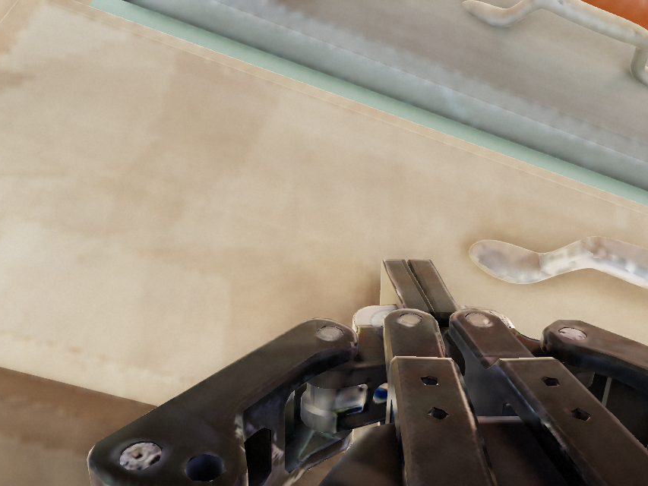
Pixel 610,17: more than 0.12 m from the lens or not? yes
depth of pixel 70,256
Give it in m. 0.150
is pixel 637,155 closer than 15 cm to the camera no
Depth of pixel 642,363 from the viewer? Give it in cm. 10.9
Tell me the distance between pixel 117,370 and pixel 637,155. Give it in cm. 25.3
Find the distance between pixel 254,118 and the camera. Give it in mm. 200
